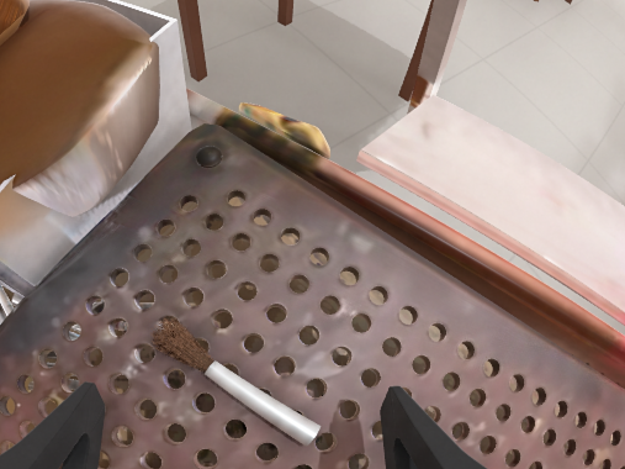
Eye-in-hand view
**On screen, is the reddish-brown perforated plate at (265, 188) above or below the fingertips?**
Above

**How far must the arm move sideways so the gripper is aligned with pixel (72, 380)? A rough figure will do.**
9 cm to the left

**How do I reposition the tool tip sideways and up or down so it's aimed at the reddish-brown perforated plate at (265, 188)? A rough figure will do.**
1 cm to the right and 3 cm up

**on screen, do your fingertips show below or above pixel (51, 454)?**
Above

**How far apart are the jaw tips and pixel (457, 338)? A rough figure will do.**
About 9 cm

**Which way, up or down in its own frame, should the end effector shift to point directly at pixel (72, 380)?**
Down

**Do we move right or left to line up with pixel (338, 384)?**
Right

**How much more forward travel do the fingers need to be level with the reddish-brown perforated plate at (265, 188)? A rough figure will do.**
About 8 cm

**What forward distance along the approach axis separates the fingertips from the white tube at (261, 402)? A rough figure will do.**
About 1 cm

